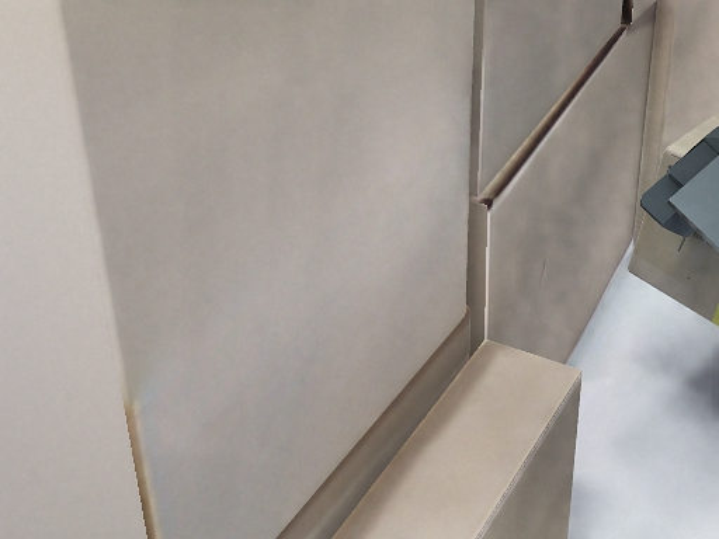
The spot at (252, 89) has a depth from the camera of 42 centimetres.
The 3D distance between the spot at (485, 93) and the spot at (316, 134) comes to 18 centimetres.
The spot at (634, 239) appears at a camera distance of 104 centimetres.
The spot at (485, 93) has a depth from the camera of 62 centimetres.
From the viewpoint of this photo, the spot at (407, 463) is 60 centimetres away.
